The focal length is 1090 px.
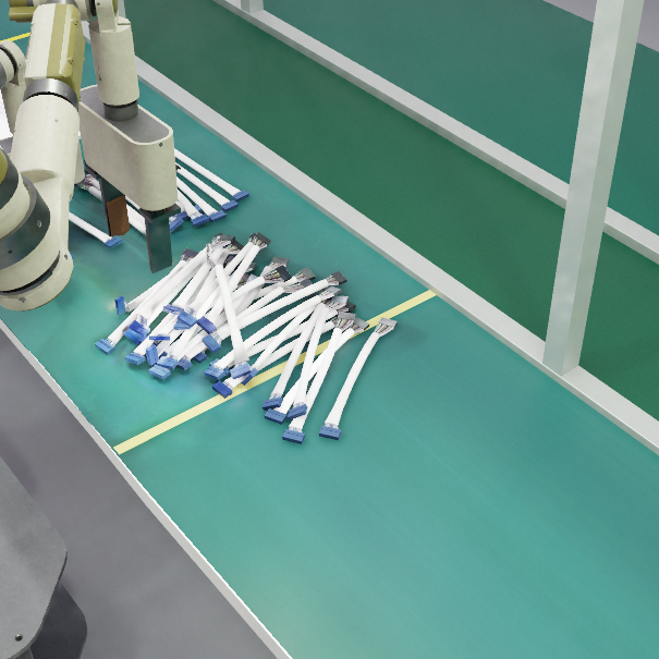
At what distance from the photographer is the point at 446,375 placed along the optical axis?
60.57 inches

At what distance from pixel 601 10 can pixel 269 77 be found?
1148 millimetres

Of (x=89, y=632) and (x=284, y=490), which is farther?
(x=89, y=632)

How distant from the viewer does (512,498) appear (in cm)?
136.5

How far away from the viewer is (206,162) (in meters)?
1.975

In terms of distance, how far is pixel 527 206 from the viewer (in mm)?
1871

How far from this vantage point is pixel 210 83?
2222 millimetres

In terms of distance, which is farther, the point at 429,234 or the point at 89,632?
the point at 89,632

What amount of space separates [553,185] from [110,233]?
890 millimetres

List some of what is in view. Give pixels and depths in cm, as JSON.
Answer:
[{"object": "cable harness", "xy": [296, 348], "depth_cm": 155.6}]

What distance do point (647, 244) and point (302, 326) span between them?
590 millimetres

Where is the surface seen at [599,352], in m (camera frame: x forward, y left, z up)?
(1.582, -0.397, -0.033)

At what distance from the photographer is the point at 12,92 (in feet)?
5.105

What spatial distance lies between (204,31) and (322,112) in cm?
45.2

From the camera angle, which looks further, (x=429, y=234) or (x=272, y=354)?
(x=429, y=234)

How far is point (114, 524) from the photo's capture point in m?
2.290

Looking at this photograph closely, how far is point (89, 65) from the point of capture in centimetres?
226.8

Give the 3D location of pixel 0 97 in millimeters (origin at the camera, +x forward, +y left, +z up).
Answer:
(2160, 649, 459)
